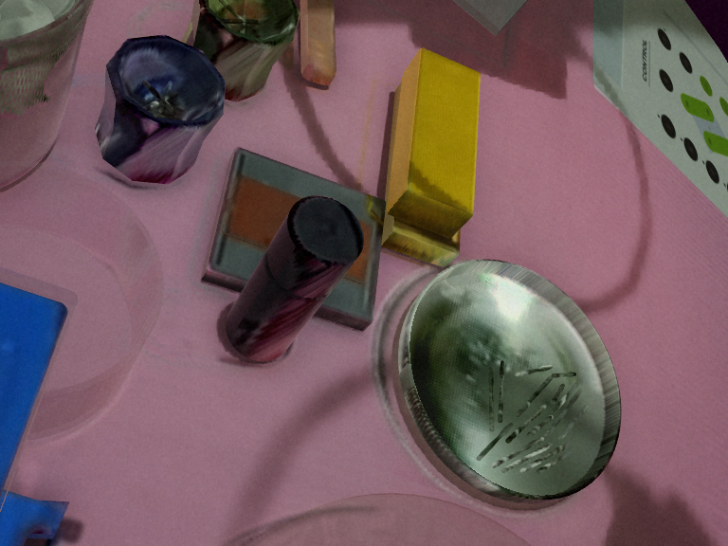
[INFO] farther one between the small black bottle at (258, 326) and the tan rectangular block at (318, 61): tan rectangular block
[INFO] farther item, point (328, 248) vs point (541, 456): point (541, 456)
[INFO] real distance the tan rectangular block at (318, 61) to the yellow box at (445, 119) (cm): 5
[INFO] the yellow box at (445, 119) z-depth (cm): 28
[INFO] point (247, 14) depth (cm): 28
